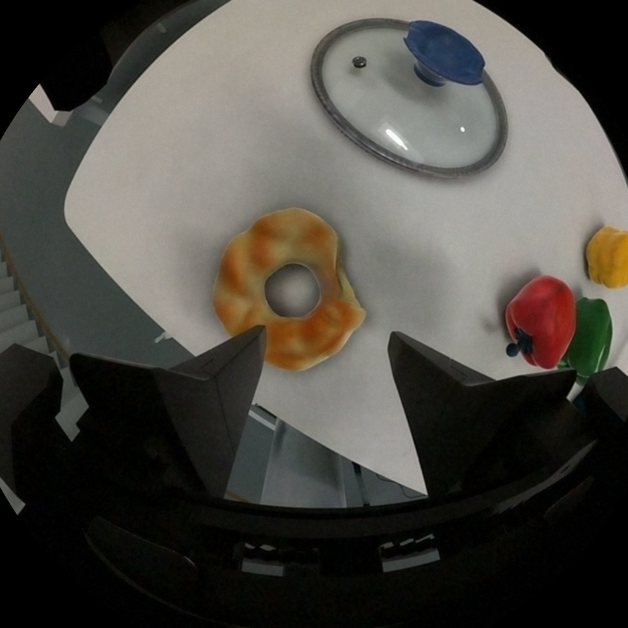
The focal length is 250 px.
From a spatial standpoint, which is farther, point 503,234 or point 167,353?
point 167,353

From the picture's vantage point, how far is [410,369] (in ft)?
0.285

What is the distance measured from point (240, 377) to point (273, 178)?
134 mm

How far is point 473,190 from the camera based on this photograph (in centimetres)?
14.8

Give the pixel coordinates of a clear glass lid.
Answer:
(453, 113)

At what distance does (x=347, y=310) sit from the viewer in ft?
0.486

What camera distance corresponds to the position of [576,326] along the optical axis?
14.4cm

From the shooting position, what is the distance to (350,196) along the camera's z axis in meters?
0.153

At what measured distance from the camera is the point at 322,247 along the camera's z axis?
0.140 meters

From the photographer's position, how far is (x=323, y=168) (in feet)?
0.484

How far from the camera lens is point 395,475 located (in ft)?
0.729

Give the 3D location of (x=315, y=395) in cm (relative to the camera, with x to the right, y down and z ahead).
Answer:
(0.1, 6.6, 19.2)

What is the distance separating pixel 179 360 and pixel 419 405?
3.780 ft

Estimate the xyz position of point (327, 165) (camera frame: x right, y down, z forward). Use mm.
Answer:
(9, -101, 147)

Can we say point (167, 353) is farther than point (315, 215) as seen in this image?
Yes

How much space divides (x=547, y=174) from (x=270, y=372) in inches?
12.80

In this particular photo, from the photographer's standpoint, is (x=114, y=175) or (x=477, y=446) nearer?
(x=477, y=446)

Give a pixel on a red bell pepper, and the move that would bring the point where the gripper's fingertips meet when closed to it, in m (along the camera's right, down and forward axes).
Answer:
(554,324), offset (0.161, -0.005, 0.003)

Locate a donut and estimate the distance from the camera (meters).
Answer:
(328, 330), 0.148 meters

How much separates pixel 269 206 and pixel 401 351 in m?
0.125
